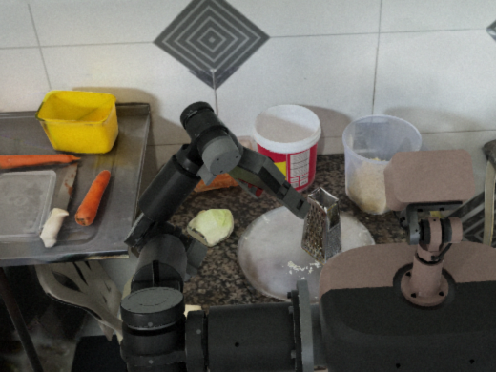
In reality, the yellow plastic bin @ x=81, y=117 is 0.20 metres wide.
